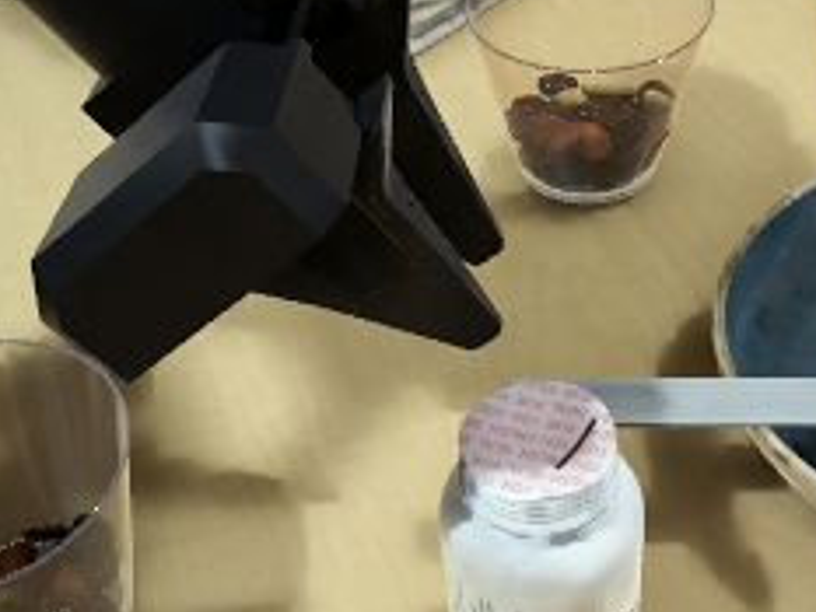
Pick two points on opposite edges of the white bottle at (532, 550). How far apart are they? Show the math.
Actual size ≈ 4.7 cm
Edge pixels: (442, 550), (640, 550)
Size in pixels = 640 − 442 = 198 px
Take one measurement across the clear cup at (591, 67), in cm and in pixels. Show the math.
Actual size ≈ 7.8 cm
Edge pixels: (497, 101), (707, 26)
Size in pixels = √((707 − 497)² + (101 − 26)²) = 223 px
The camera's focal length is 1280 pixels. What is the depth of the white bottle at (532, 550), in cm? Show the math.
Depth = focal length × actual size ÷ size in pixels = 1280 × 4.7 ÷ 198 = 30.4 cm
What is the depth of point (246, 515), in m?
0.393
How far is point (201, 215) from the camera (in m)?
0.216
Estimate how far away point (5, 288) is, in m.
0.468
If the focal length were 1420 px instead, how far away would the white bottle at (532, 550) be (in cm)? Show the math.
Depth = focal length × actual size ÷ size in pixels = 1420 × 4.7 ÷ 198 = 33.7 cm
